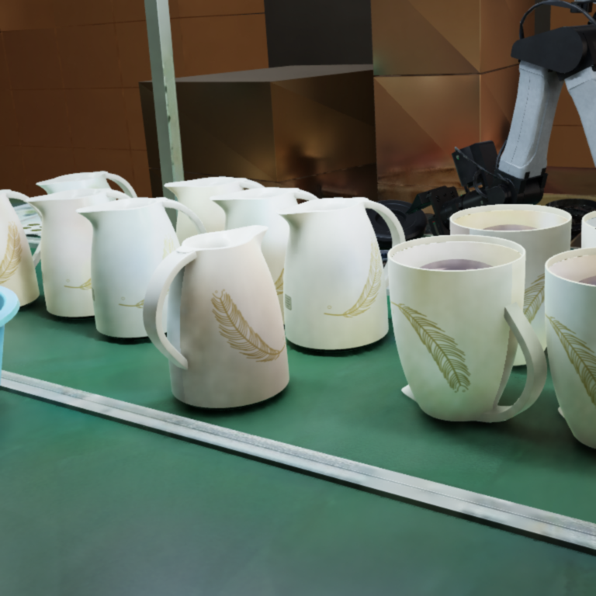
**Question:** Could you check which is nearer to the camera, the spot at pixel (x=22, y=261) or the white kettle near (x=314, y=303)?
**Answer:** the white kettle near (x=314, y=303)

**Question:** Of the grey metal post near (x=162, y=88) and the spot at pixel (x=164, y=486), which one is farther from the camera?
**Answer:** the grey metal post near (x=162, y=88)

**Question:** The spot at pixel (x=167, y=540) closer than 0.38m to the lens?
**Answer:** nope

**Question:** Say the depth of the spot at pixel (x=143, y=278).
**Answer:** 1.26m

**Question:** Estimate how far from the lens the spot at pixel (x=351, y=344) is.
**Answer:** 1.18m

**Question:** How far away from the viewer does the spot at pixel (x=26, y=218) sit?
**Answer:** 2.15m

